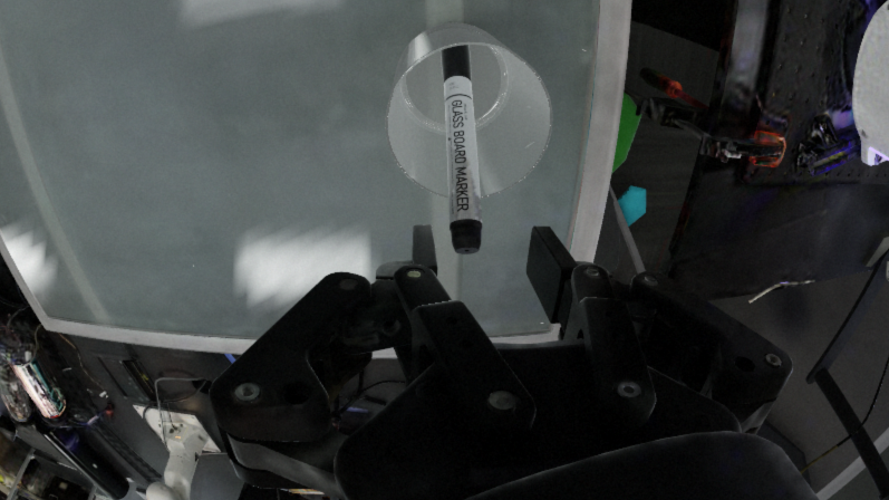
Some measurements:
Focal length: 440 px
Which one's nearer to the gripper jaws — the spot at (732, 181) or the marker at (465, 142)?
the marker at (465, 142)
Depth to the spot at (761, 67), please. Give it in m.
approx. 0.279 metres
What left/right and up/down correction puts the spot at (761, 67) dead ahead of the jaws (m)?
right: 0.274 metres, up: 0.087 metres
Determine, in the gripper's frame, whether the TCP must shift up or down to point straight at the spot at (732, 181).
down
